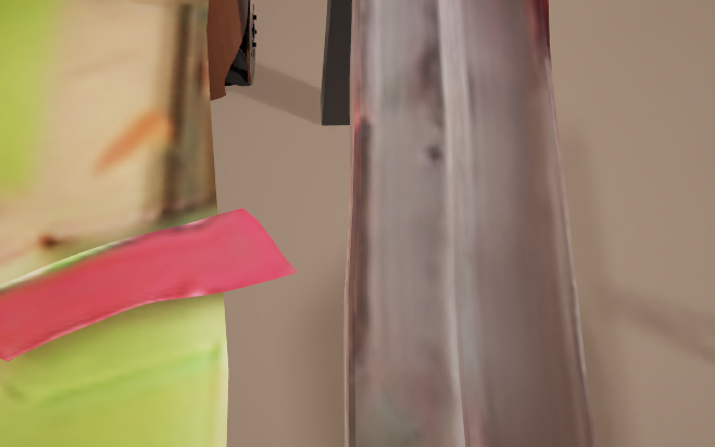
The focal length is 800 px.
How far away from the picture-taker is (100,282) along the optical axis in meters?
0.228

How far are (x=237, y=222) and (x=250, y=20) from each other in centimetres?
81.9

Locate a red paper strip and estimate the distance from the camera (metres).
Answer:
(235,257), 0.234 metres

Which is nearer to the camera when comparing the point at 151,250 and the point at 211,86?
the point at 151,250

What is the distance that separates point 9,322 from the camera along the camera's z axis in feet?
0.736

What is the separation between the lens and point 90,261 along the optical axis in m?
0.233

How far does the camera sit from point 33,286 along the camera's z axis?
23.0 cm

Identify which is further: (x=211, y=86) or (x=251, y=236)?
(x=211, y=86)

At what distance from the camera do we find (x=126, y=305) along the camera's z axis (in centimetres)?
22.5

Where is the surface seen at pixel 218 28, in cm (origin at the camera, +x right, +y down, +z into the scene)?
(-15.9, -22.2, 91.5)

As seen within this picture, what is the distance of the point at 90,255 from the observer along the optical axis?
0.234 meters

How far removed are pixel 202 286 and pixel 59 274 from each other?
0.042 m

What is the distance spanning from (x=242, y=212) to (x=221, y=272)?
0.020 metres

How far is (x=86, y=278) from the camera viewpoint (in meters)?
0.230

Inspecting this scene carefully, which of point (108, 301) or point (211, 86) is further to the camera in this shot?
point (211, 86)

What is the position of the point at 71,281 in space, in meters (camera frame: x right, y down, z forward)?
(-0.082, 0.016, 0.230)

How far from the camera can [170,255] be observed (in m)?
0.232
